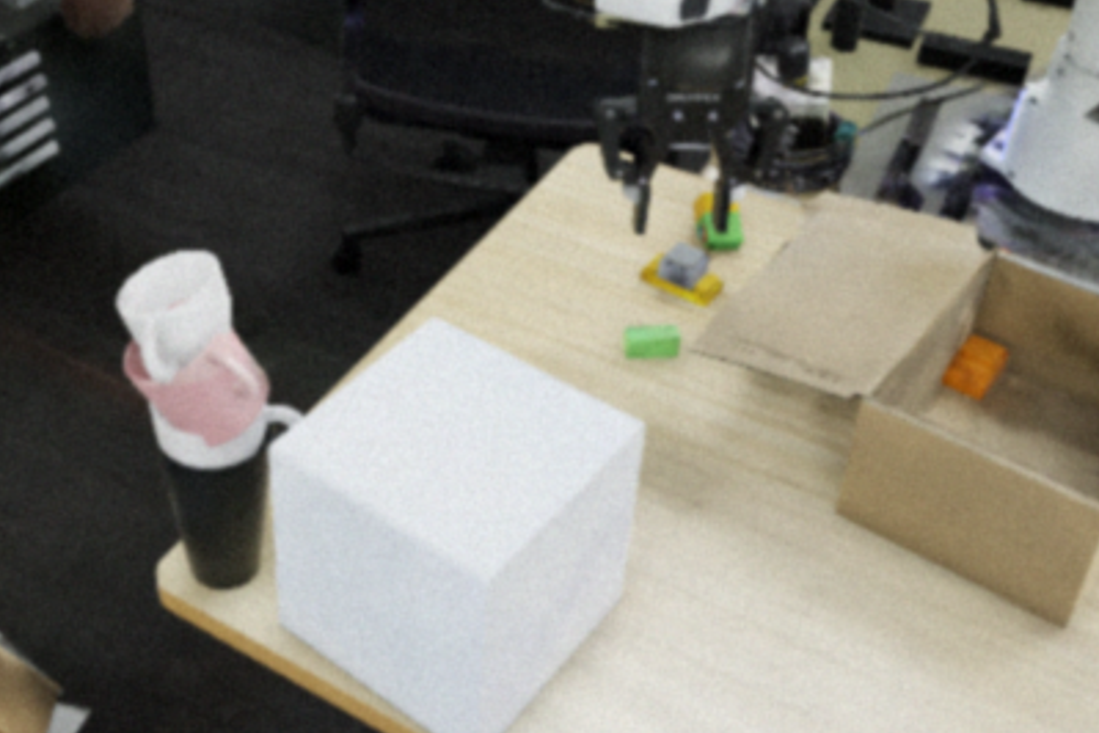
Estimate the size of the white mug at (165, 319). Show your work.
Real span ≈ 6.2 cm
Endpoints: (132, 335), (228, 290)
Span in pixels = √((228 − 132)² + (335 − 290)²) = 106 px
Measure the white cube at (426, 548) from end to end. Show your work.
Real span ≈ 22.8 cm
Endpoints: (341, 669), (550, 376)
Span in pixels = √((550 − 341)² + (669 − 376)²) = 360 px
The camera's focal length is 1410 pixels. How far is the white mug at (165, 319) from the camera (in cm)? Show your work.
Distance from the camera = focal length × real span ÷ span in pixels = 1410 × 6.2 ÷ 106 = 82.5 cm
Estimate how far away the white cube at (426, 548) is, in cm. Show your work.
Distance from the camera = focal length × real span ÷ span in pixels = 1410 × 22.8 ÷ 360 = 89.3 cm
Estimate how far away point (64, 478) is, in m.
2.235
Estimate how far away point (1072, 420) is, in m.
1.078
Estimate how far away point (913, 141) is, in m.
1.472
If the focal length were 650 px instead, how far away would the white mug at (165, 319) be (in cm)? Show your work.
Distance from the camera = focal length × real span ÷ span in pixels = 650 × 6.2 ÷ 106 = 38.0 cm
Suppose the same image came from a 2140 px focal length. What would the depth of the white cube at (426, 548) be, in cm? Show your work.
Distance from the camera = focal length × real span ÷ span in pixels = 2140 × 22.8 ÷ 360 = 135.5 cm
